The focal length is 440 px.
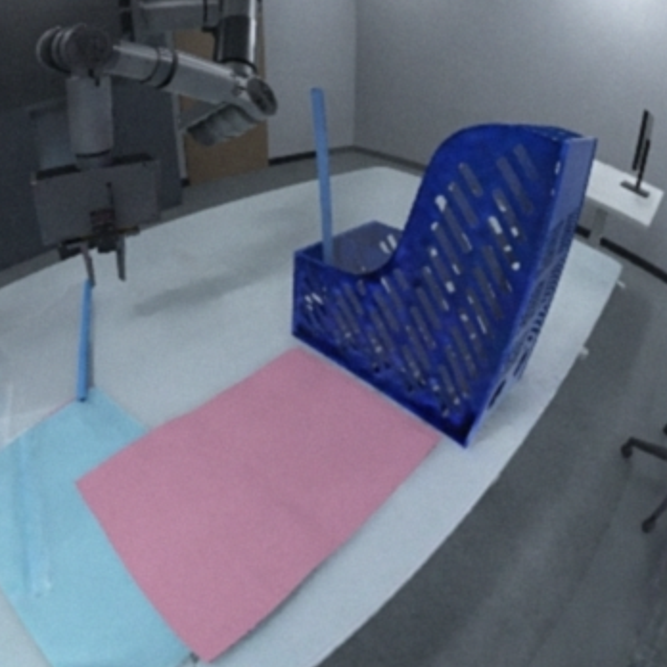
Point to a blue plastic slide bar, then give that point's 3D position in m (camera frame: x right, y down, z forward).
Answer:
(315,102), at (-0.008, -0.223, 0.385)

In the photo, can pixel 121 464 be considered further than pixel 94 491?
Yes

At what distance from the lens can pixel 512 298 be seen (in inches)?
13.75

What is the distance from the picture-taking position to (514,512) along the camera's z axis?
1.230m

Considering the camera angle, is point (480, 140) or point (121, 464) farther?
point (121, 464)

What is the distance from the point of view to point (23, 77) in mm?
581

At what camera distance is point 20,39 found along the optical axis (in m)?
0.536

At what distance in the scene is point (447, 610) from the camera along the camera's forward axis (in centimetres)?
96.3

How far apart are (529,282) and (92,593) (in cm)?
43.2

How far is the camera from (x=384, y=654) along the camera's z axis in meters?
0.856

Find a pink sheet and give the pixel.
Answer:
(263, 528)

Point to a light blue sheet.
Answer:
(39,503)

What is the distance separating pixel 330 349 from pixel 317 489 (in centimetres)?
19.5

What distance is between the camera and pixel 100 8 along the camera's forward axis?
0.585 metres

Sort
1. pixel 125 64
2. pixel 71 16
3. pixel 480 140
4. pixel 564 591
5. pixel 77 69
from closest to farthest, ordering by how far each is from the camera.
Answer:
1. pixel 480 140
2. pixel 77 69
3. pixel 125 64
4. pixel 71 16
5. pixel 564 591

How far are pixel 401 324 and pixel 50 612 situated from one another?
1.382 feet

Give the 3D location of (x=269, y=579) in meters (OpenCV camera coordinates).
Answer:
(-0.043, 0.191, 0.299)

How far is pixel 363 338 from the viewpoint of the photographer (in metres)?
0.489

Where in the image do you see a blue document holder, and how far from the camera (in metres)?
[566, 146], 0.266 metres

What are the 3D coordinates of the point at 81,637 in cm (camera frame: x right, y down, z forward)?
(-18.3, 23.2, 23.3)

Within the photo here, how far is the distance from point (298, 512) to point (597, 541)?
131.1cm
